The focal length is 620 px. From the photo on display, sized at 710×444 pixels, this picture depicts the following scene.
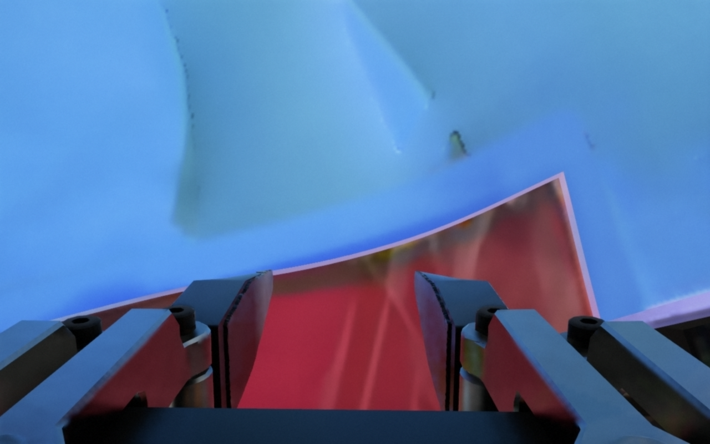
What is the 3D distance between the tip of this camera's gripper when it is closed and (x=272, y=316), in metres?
0.07

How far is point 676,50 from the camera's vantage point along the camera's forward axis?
22.5 cm

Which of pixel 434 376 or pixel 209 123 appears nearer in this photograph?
pixel 434 376

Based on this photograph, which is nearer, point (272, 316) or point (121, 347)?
point (121, 347)

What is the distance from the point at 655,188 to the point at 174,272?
183mm

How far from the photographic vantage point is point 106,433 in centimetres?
6.3

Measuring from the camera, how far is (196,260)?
0.24 meters

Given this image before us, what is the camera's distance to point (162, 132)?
253mm

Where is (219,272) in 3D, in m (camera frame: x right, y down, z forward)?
(-0.053, 0.020, 0.241)

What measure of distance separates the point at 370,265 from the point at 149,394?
0.14 meters

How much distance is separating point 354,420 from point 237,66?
0.21 metres

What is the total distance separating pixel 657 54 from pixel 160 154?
0.20 metres

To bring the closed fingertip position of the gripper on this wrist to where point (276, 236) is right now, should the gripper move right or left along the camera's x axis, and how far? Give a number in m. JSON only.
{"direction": "left", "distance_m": 0.028}

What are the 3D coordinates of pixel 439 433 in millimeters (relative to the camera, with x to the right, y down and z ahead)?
(9, 22, 64)

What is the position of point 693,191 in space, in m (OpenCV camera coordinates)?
(0.120, -0.011, 0.218)

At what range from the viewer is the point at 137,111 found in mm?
256

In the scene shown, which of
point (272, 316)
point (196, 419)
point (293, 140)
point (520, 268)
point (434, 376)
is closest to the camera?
point (196, 419)

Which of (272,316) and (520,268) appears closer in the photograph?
(520,268)

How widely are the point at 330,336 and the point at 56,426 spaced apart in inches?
6.22

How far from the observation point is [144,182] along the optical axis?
0.823 ft

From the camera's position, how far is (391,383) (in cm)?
19.7

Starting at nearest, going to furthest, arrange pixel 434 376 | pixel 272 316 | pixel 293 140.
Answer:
1. pixel 434 376
2. pixel 272 316
3. pixel 293 140

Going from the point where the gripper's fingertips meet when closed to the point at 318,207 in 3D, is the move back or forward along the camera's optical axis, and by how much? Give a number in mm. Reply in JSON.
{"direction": "forward", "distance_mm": 78}

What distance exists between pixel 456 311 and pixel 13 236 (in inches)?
8.63

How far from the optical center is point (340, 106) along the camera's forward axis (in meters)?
0.24

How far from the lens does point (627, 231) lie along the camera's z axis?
22.0cm

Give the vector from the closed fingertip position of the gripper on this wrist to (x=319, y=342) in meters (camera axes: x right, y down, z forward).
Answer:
(-0.009, 0.026, 0.050)
